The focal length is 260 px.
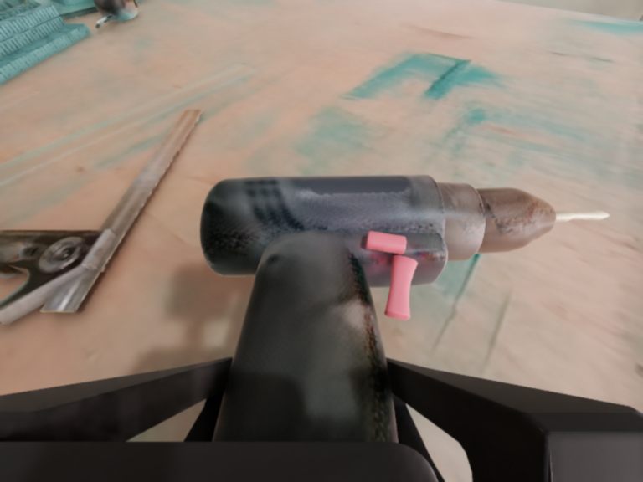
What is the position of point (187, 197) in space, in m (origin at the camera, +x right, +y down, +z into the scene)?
(-0.142, -0.047, 0.272)

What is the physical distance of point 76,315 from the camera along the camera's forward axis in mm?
200

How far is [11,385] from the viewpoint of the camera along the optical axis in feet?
0.57

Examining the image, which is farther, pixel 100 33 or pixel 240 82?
pixel 100 33

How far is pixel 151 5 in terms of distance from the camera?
0.69 m

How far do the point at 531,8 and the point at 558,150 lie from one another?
581mm

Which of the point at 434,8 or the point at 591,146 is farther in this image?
the point at 434,8

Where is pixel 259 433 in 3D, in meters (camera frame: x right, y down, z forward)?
(-0.017, 0.052, 0.069)

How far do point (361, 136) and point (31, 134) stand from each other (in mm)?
446

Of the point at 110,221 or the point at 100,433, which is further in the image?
the point at 110,221

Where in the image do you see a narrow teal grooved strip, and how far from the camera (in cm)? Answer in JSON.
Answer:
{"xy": [18, 25], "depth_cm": 48.4}

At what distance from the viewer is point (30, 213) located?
0.862 feet

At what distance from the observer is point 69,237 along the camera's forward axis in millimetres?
221

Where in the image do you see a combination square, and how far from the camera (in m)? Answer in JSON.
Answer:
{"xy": [79, 266], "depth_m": 0.207}

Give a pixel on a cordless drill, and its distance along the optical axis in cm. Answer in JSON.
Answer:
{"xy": [321, 343], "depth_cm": 8.4}

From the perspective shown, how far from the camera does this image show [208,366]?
0.261 ft

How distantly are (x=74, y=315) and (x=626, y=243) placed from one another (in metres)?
0.47

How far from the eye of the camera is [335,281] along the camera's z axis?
100 mm

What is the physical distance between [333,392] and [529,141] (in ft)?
1.27

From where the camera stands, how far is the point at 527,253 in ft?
0.73

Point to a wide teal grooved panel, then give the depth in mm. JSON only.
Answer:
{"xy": [13, 64], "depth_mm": 451}
